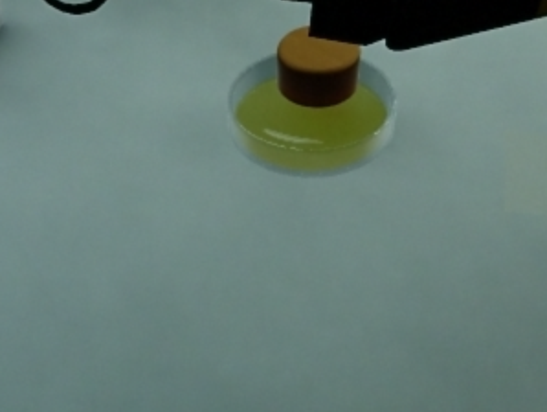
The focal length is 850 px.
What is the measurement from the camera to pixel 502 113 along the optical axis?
0.54 meters

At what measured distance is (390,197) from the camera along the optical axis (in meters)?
0.49

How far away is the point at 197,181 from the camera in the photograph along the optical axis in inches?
19.80

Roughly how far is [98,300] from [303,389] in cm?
11.9

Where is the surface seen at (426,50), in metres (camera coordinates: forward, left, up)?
(0.593, -0.103, 0.105)

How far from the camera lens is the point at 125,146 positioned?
1.726ft

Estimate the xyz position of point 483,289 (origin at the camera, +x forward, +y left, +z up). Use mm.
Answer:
(444, -107, -43)

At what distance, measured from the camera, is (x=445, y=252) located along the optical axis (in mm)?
462

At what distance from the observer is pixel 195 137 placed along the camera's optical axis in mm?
532

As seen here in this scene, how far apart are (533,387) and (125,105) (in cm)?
30.5

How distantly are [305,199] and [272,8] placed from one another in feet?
0.66

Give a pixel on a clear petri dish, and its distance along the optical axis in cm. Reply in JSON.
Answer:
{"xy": [261, 140], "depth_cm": 49.5}

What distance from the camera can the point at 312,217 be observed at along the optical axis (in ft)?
1.58

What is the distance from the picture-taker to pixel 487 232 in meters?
0.47
